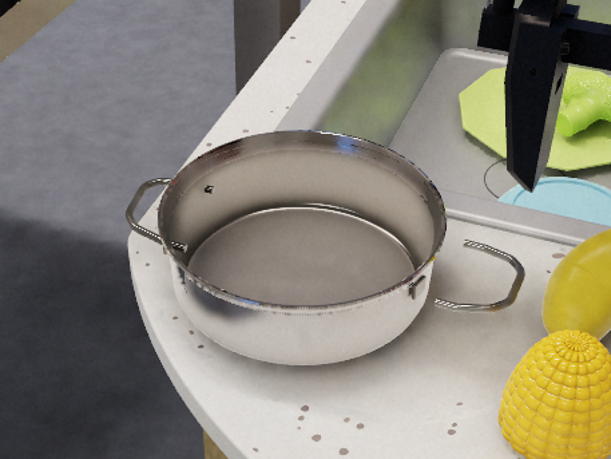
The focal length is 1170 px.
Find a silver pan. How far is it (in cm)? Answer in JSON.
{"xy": [241, 210], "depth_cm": 44.8}
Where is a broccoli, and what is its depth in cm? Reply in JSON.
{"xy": [586, 106], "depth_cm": 59.2}
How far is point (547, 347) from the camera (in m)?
0.346
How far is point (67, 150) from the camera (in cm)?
138.4
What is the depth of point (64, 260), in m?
1.232
